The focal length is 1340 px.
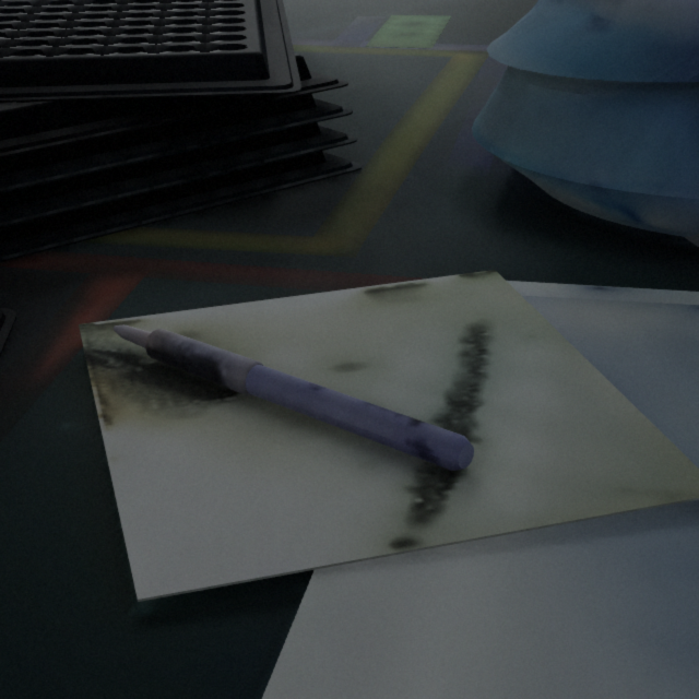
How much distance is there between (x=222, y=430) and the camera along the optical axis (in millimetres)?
351

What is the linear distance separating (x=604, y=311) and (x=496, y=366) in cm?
5.9

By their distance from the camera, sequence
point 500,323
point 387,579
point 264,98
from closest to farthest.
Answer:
point 387,579 → point 500,323 → point 264,98

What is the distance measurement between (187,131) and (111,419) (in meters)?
0.199

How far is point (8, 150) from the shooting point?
0.472 meters

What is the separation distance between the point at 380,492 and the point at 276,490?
2.5 cm

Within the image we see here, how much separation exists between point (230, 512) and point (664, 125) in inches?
9.55

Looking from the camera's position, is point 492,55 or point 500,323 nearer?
point 500,323

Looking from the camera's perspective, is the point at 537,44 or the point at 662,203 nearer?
the point at 662,203

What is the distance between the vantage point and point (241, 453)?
33.9 cm

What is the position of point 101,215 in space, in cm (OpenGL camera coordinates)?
(-9.5, 5.1, -51.1)

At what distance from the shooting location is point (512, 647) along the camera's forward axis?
26.6cm

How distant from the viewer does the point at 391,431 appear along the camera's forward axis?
13.07 inches

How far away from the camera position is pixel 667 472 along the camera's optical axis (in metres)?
0.322

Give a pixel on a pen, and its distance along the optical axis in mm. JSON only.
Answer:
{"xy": [403, 426], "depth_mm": 331}

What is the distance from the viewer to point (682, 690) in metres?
0.253

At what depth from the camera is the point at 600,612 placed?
0.906ft

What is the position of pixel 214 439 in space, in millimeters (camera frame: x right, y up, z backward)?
(-35, -23, -347)
